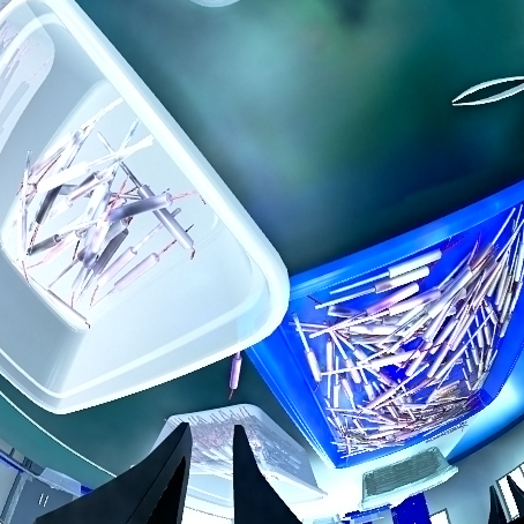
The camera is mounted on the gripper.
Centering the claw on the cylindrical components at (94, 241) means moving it 57 mm to the left and 76 mm up.
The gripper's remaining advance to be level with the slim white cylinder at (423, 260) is 47 mm.
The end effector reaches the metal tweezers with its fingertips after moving 126 mm to the right, 155 mm up and 24 mm forward.
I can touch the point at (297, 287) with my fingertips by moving 36 mm to the right, 56 mm up and 31 mm forward.
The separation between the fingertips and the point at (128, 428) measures 244 mm.
